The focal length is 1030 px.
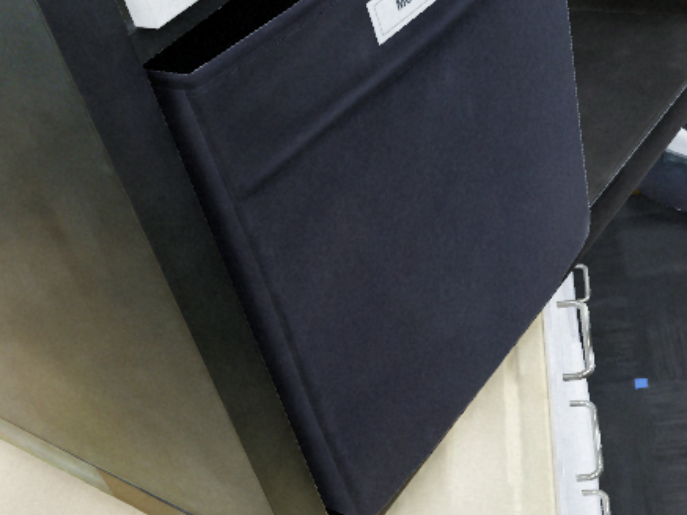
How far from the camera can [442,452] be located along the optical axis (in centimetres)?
73.9

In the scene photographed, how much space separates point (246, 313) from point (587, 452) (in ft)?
2.792

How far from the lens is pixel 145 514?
0.766m

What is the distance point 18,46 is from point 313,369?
0.238m

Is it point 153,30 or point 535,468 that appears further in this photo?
point 535,468

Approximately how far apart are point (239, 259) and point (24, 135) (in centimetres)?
12.5

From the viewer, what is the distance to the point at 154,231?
49.0 centimetres

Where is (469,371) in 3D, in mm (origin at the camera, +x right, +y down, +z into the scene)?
(86, 78, 703)

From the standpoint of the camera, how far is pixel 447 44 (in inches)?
23.65

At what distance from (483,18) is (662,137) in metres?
0.382

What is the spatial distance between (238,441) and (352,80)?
0.209 meters

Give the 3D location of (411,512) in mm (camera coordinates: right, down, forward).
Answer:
(46, 176, 703)

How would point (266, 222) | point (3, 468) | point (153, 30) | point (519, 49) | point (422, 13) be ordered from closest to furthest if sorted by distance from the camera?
point (153, 30) → point (266, 222) → point (422, 13) → point (519, 49) → point (3, 468)

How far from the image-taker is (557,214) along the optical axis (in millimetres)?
762

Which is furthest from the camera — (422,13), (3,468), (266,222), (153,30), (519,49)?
(3,468)

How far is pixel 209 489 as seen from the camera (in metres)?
0.647

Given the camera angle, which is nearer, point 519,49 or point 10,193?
point 10,193

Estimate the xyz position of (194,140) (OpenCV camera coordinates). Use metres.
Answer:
(-0.072, -0.056, 0.495)

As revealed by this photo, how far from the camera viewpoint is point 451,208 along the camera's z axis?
0.643 m

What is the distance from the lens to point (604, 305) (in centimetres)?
209.5

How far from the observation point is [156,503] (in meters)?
0.726

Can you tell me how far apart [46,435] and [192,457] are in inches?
8.24
